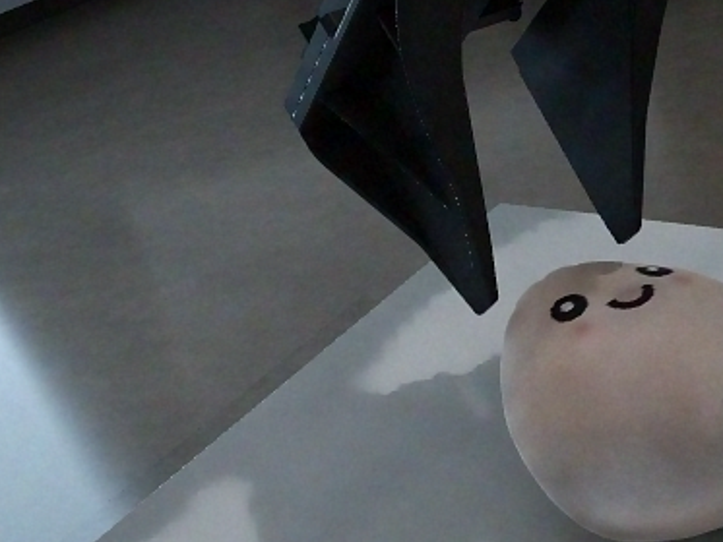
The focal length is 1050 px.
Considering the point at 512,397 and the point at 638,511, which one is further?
the point at 512,397

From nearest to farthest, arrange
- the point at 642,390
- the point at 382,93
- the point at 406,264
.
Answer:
1. the point at 642,390
2. the point at 382,93
3. the point at 406,264

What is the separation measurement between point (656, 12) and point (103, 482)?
154.9cm

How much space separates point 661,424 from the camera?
0.919ft

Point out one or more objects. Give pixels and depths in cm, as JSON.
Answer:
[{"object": "pink dumpling toy", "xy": [669, 374], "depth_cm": 28.3}]

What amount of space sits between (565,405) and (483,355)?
133mm

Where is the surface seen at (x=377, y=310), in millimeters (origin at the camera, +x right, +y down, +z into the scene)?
(7, 18, 479)

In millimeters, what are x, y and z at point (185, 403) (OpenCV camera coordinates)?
(-308, 233, 1865)

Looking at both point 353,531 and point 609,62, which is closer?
point 609,62

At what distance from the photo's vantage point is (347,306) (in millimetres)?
2029

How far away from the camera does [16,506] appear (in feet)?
5.636

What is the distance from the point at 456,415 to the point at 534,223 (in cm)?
15.3

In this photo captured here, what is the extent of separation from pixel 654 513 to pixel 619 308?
0.194 feet

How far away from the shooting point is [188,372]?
77.00 inches

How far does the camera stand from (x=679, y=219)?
6.612ft

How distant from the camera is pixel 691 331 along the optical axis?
0.289 m

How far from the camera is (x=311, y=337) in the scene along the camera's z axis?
195.9cm

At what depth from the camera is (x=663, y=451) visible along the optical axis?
0.918 ft
